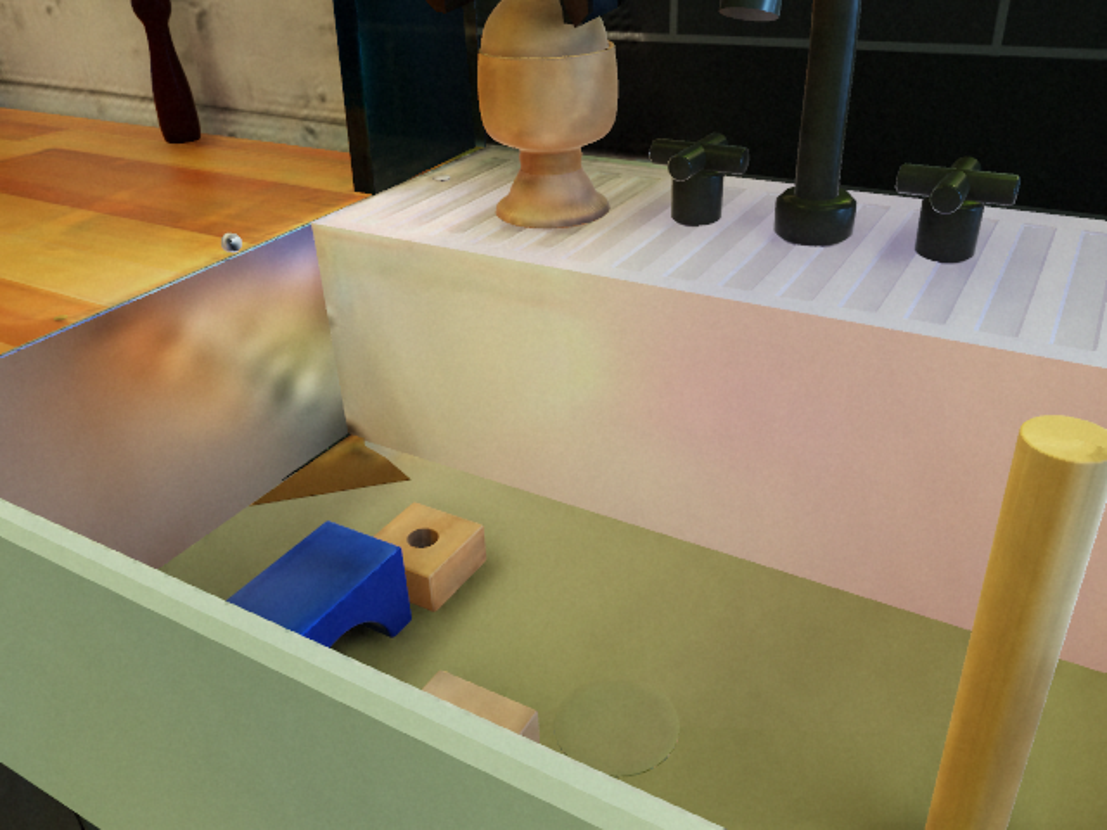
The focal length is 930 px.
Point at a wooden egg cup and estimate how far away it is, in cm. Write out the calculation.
Location: (511, 101)
Edge pixels: (546, 57), (557, 228)
Span in the image = sqrt((557 - 546)^2 + (228 - 57)^2) = 171 px
Real span: about 5.7 cm
Distance = focal length * real span / span in the image = 930 * 5.7 / 171 = 31.0 cm
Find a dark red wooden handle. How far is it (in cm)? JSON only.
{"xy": [170, 120], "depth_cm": 44.7}
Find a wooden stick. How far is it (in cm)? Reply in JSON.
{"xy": [1005, 633], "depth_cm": 16.6}
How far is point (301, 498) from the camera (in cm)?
35.0
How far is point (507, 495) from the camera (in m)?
0.35
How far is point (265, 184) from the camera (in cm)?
38.9
